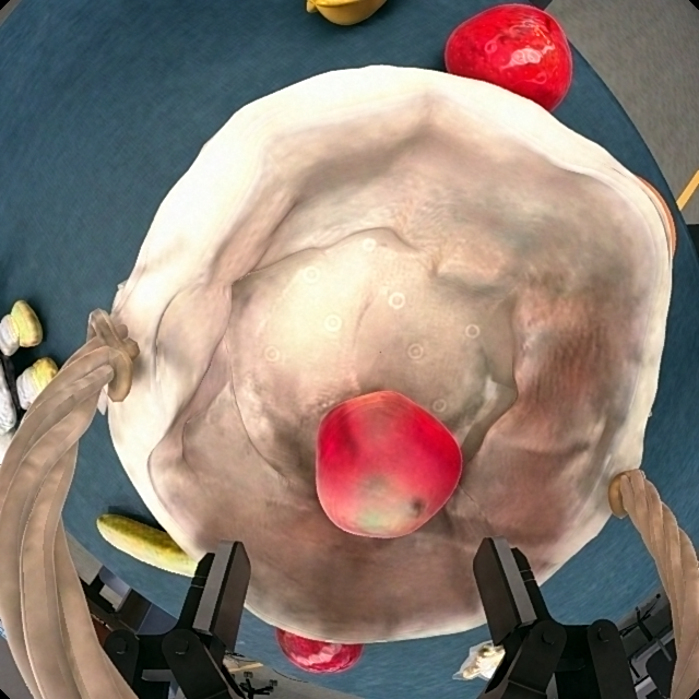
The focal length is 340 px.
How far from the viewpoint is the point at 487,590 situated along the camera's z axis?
8.8 centimetres

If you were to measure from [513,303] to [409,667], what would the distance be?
501mm

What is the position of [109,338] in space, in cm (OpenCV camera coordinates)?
(-6.5, -0.3, 7.5)

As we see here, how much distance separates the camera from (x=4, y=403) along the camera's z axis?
0.16m

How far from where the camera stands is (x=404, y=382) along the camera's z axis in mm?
191

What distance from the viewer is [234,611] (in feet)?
0.27

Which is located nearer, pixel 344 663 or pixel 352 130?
pixel 352 130

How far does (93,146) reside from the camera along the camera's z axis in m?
0.17

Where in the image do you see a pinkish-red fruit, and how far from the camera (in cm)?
(400, 443), 14.5 cm

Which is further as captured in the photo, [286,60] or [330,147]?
[286,60]

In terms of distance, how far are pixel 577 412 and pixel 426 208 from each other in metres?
0.11

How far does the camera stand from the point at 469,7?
5.83 inches

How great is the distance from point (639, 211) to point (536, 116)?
43 mm

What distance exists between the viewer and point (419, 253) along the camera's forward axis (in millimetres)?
164

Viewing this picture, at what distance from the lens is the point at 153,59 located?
155mm

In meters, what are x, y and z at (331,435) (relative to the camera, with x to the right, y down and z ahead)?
(-0.008, 0.037, 0.142)

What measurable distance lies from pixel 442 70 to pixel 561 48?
0.09 m

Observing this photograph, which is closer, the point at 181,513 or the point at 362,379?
the point at 181,513
